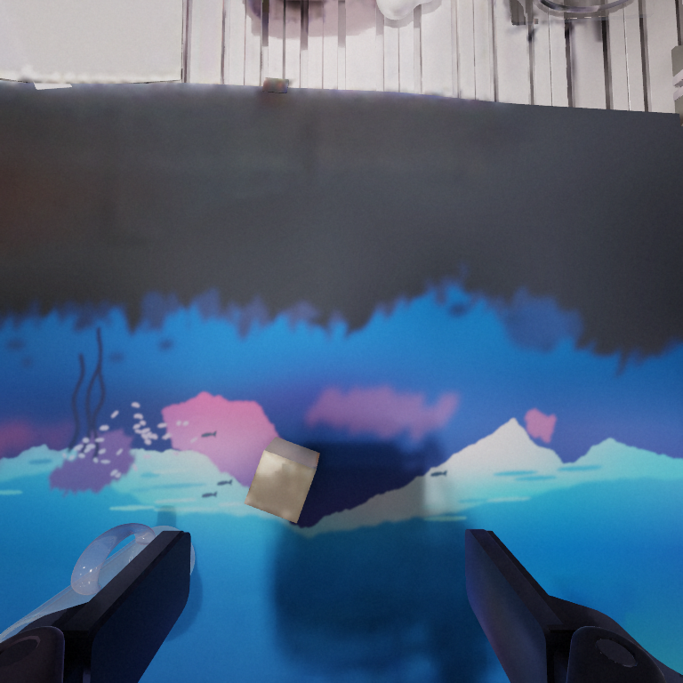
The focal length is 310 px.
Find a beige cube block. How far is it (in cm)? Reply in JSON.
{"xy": [269, 491], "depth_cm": 27.5}
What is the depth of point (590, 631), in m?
0.055
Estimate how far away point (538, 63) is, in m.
0.361
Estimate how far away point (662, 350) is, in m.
0.338
